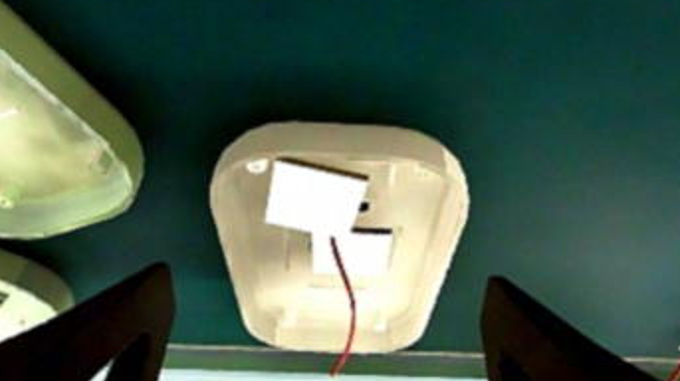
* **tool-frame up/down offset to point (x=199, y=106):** 0.04 m up
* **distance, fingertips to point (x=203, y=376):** 0.11 m
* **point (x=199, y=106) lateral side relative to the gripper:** left
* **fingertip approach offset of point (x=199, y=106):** 0.01 m
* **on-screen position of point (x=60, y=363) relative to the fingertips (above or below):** below
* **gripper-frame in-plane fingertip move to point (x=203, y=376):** 0.05 m left, 0.08 m down
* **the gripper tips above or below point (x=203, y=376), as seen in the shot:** above
